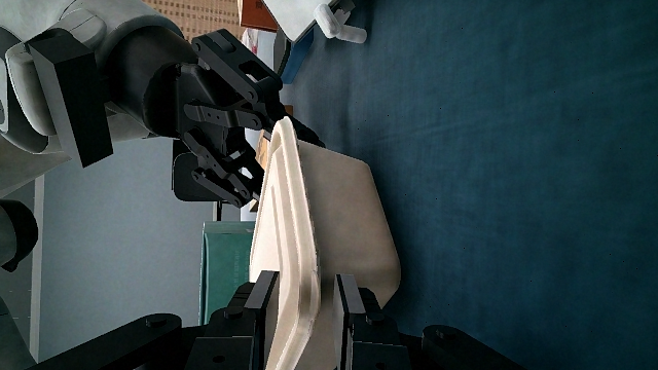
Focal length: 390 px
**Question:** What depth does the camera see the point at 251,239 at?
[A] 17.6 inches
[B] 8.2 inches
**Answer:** [A]

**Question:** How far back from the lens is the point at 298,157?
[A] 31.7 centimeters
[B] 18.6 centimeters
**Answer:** [B]

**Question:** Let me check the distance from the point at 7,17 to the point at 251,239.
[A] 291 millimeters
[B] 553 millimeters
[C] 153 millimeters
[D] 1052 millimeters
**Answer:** [A]

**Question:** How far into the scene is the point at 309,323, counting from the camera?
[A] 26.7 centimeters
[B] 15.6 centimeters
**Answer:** [B]

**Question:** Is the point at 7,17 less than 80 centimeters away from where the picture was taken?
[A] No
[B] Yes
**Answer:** [B]

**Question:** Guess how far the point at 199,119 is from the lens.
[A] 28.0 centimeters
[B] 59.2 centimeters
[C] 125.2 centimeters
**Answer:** [A]

